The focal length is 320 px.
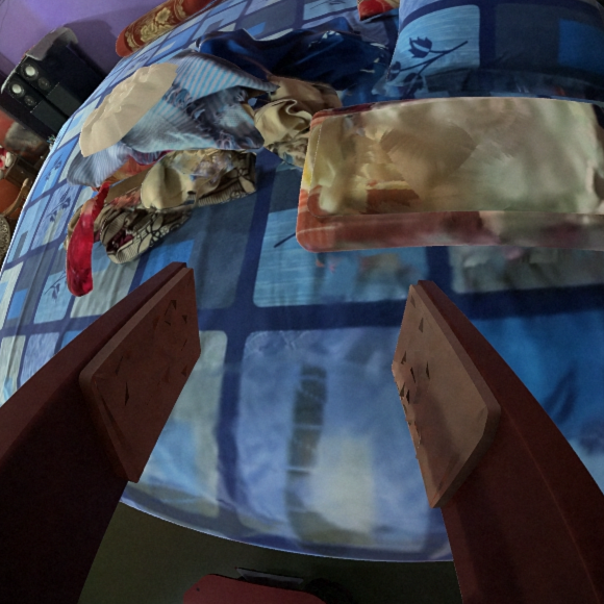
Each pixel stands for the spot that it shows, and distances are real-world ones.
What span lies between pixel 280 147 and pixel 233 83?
118mm

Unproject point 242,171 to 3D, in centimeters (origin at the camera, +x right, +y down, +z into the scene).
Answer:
(-8.2, -17.8, 41.3)

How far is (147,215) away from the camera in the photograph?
0.462 m

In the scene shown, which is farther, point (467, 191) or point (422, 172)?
point (422, 172)

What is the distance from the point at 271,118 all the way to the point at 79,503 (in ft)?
1.373

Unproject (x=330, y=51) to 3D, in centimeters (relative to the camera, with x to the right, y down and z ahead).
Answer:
(4.4, -40.8, 41.8)

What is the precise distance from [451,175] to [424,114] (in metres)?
0.086

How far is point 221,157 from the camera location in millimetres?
410

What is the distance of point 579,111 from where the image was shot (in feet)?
0.668

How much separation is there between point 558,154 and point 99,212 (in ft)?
2.213

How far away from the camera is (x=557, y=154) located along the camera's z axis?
205mm

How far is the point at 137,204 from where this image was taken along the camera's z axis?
465 millimetres

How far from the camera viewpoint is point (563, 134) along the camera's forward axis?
8.14 inches

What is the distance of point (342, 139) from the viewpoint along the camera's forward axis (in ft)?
0.975

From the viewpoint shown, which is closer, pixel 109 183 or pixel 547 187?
pixel 547 187

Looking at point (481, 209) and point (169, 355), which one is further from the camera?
point (481, 209)

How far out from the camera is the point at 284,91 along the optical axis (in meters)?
0.428
